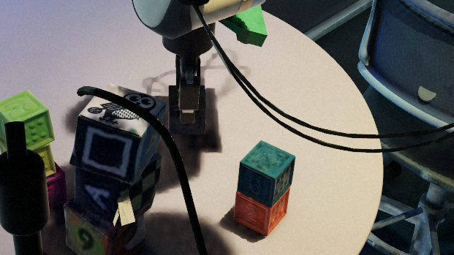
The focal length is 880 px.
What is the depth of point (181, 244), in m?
1.180
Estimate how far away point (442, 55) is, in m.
1.806
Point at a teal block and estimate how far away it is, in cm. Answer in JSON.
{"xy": [271, 181], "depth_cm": 113.3}
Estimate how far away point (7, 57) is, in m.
1.503
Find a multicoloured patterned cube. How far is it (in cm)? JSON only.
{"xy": [87, 243], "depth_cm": 112.5}
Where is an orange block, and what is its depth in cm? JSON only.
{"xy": [262, 222], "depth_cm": 118.3}
